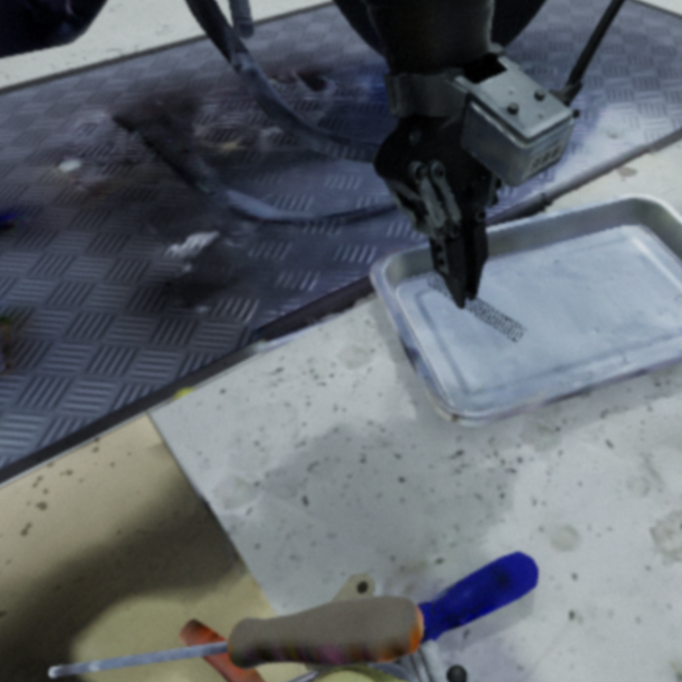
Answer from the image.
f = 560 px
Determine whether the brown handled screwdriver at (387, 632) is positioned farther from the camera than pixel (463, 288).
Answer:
no
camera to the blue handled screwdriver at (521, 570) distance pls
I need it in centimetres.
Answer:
Around 29.8 centimetres.
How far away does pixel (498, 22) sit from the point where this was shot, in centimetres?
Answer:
It's about 79.4 centimetres away.
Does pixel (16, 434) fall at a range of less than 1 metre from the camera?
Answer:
yes
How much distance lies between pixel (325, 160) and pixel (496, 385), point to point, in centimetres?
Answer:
Estimated: 39.3 centimetres.
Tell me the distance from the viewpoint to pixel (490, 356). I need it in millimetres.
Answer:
Maybe 456 millimetres.
